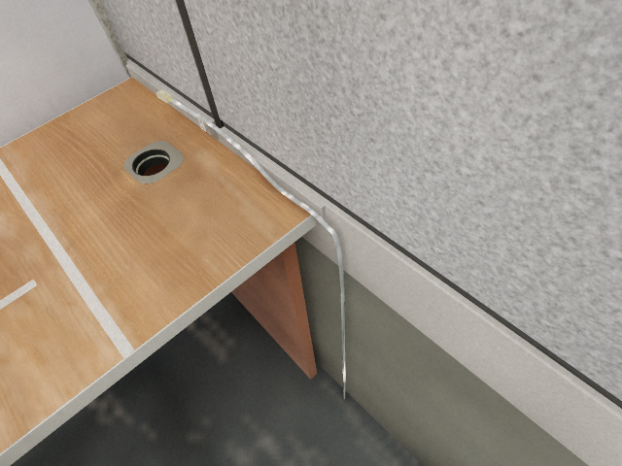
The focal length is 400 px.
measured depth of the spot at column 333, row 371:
1044 millimeters
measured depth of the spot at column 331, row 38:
312 millimeters
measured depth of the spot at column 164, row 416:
1079 millimeters
